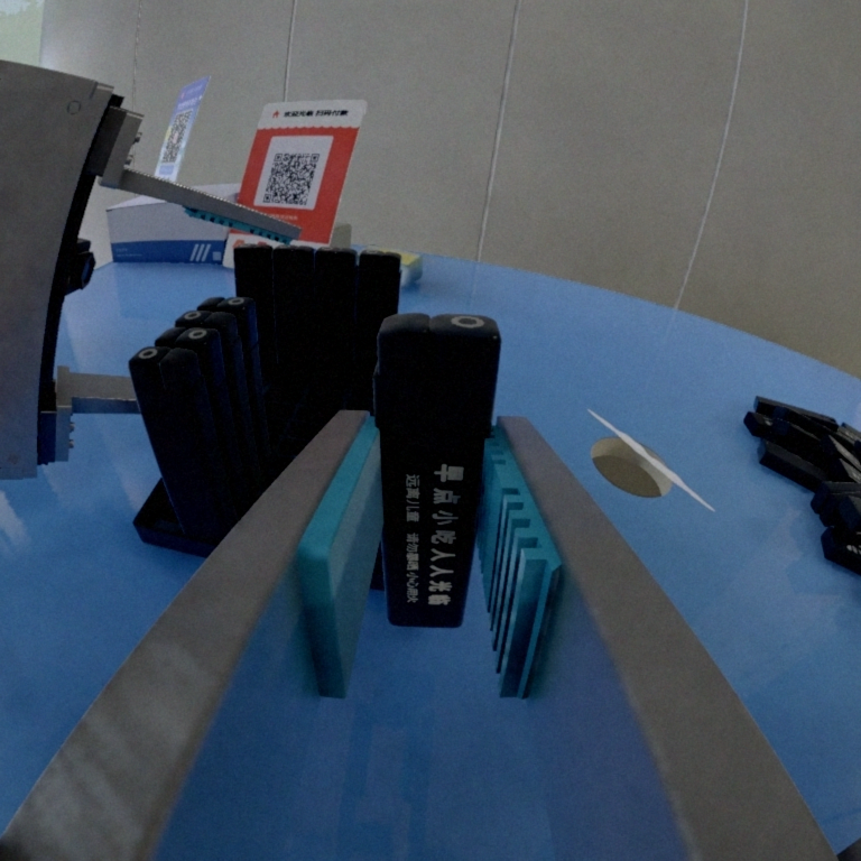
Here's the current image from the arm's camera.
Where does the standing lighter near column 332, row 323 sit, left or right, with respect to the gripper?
Left.

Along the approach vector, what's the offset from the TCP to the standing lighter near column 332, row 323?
0.133 meters.

